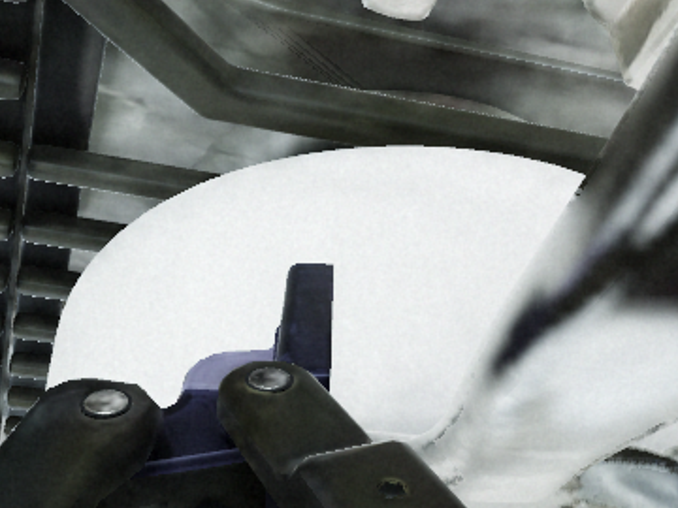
<question>Is the surface at (245,192) out past 0.3 m from the camera?
A. No
B. Yes</question>
<answer>A. No</answer>
<question>Depth of the surface at (451,437) minus depth of the surface at (253,446)?
A. 0.042 m
B. 0.029 m</question>
<answer>B. 0.029 m</answer>
<question>Which one's further back, the surface at (98,420) or the surface at (658,8)?
A. the surface at (98,420)
B. the surface at (658,8)</question>
<answer>B. the surface at (658,8)</answer>
<question>Length of the straight line joining the surface at (255,121) and the surface at (407,217)?
A. 0.141 m
B. 0.085 m
C. 0.031 m
D. 0.051 m</question>
<answer>D. 0.051 m</answer>
